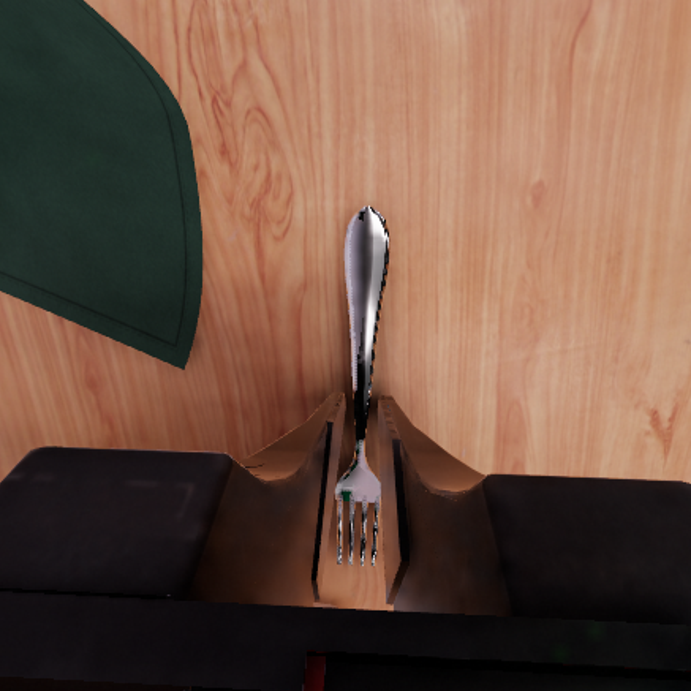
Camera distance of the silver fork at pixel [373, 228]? Maybe 13.1 cm.
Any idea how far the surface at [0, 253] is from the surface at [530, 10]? Just about 21.2 cm.
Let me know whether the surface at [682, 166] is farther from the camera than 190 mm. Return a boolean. False
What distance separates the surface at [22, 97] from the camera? About 13.0 cm from the camera.
